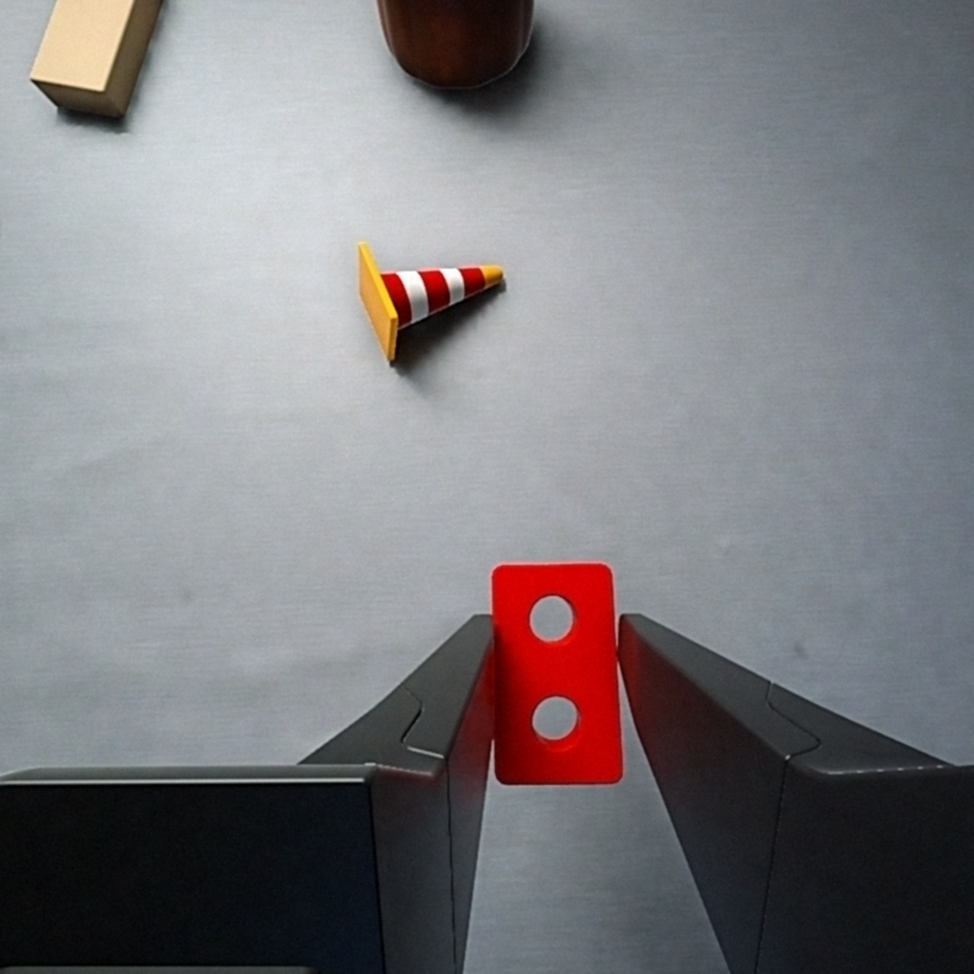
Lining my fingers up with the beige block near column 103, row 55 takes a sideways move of 151 mm to the left.
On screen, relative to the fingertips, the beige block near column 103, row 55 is higher.
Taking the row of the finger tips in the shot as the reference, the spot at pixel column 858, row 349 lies above it.
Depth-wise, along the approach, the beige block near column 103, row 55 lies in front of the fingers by 118 mm.
